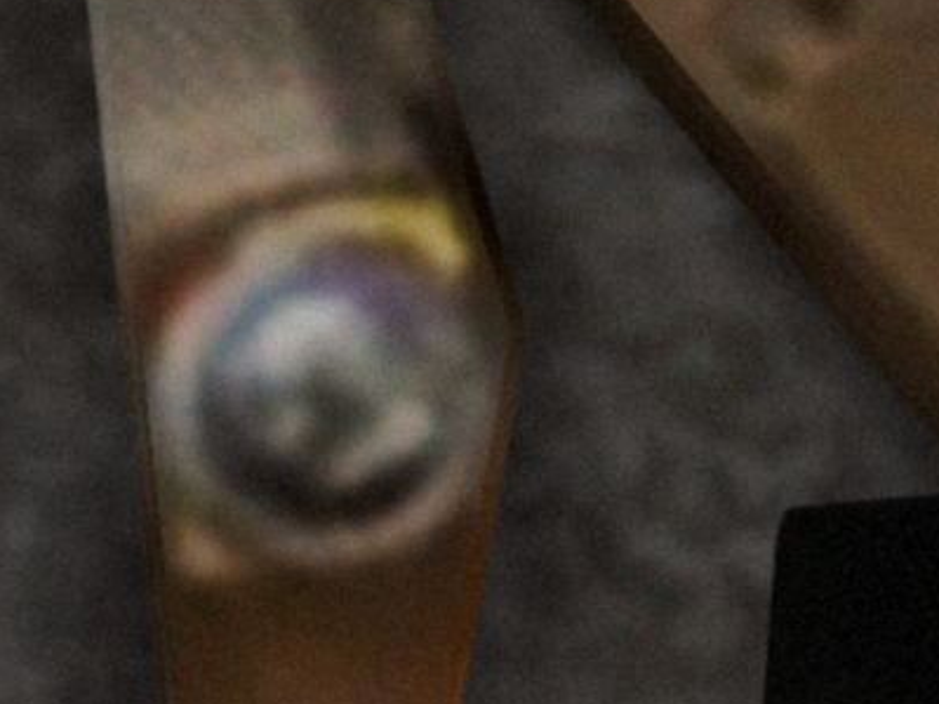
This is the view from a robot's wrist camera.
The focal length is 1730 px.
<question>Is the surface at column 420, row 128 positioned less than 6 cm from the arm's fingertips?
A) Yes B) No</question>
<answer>A</answer>
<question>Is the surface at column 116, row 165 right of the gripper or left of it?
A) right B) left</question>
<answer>B</answer>
